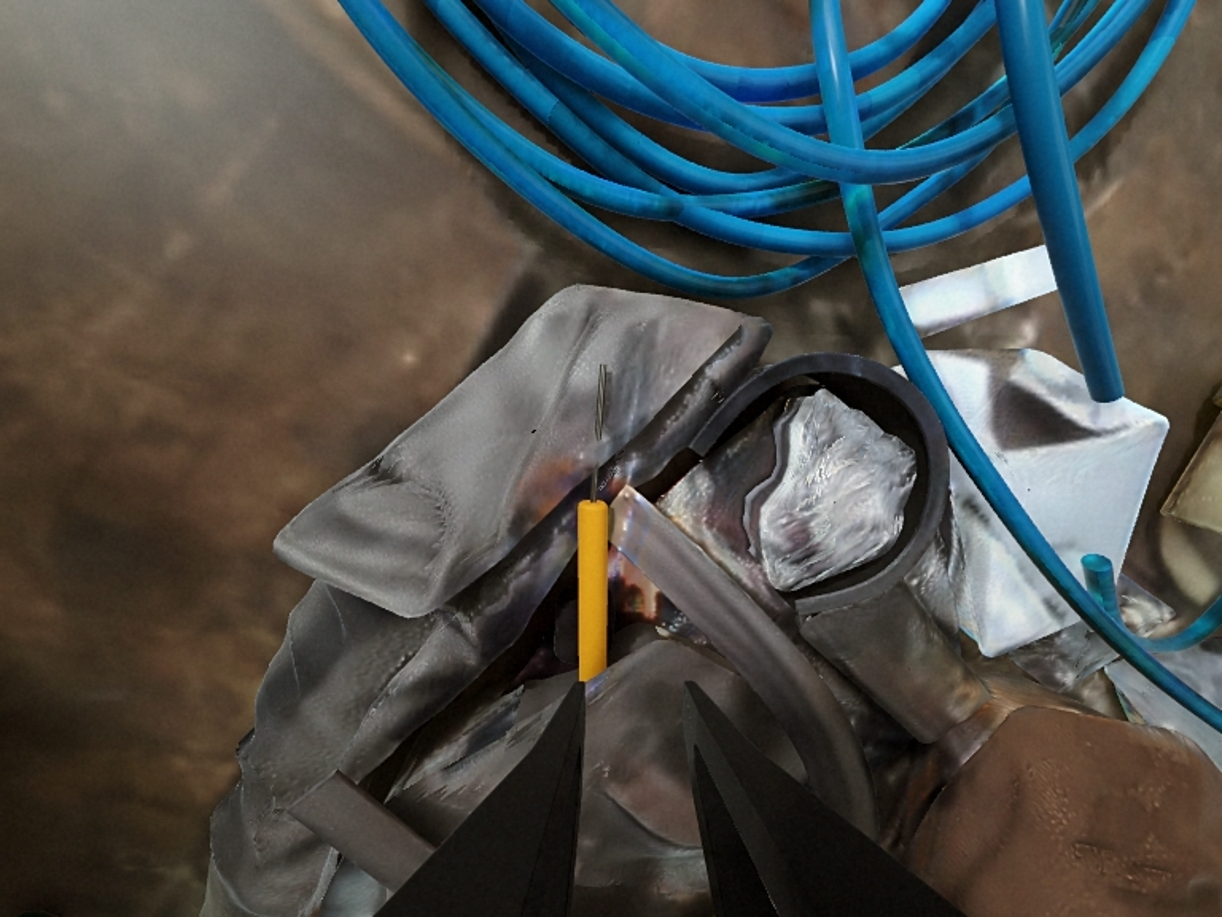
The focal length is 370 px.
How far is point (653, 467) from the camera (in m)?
0.156
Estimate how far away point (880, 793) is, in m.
0.225
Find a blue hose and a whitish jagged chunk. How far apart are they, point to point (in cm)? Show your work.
Blue hose: at (659, 156), depth ≈ 14.7 cm
Whitish jagged chunk: at (882, 479), depth ≈ 16.0 cm
Gap across the image ≈ 16.3 cm
Depth gap = 16.0 - 14.7 = 1.3 cm
Straight-line distance = √(gap across the image² + depth gap²) = √(16.3² + 1.3²) = 16.4 cm
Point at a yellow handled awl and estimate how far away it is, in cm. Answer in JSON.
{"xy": [595, 621], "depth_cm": 14.5}
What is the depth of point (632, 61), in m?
0.107
